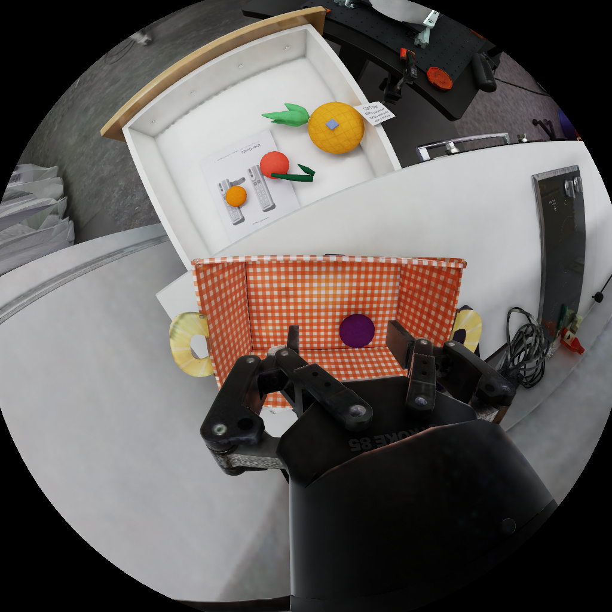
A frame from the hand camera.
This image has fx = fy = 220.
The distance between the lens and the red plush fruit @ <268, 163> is 31 centimeters.
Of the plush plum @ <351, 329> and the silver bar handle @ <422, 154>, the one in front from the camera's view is the plush plum.
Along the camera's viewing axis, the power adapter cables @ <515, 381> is 37 centimeters out.
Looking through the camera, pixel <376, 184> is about 24 centimeters away.
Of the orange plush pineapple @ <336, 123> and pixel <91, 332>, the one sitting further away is the orange plush pineapple @ <336, 123>.
